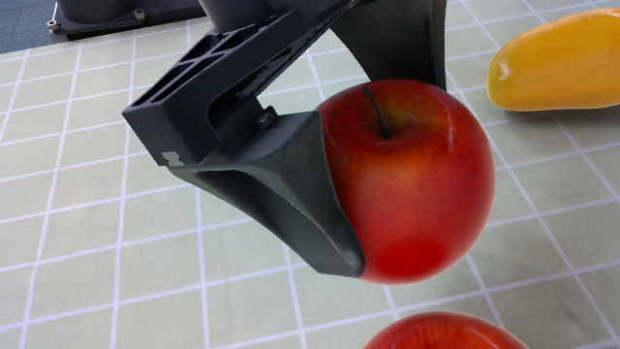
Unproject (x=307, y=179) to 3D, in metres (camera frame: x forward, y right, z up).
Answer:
(0.160, -0.001, -0.002)

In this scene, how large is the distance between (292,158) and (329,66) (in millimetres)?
291

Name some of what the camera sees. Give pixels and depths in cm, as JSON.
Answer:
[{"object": "red apple", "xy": [374, 144], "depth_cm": 18.5}]

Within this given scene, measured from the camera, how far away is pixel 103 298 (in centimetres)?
29.9

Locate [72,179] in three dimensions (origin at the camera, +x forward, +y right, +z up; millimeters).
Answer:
(366, -157, -4)

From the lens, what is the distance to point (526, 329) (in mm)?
264

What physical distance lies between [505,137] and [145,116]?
0.271m

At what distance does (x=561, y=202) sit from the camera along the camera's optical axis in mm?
315

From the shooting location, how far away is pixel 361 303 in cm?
28.2

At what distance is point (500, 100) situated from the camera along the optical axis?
347 millimetres

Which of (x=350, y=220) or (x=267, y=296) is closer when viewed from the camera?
(x=350, y=220)

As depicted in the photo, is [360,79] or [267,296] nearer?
[267,296]

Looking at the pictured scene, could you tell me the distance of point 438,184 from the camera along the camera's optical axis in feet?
0.589

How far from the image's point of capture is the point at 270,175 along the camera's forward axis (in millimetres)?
150

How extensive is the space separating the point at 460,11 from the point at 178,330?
34.4 centimetres

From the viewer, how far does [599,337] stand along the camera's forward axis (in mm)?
258

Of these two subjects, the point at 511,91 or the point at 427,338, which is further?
the point at 511,91

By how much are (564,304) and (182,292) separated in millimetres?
195
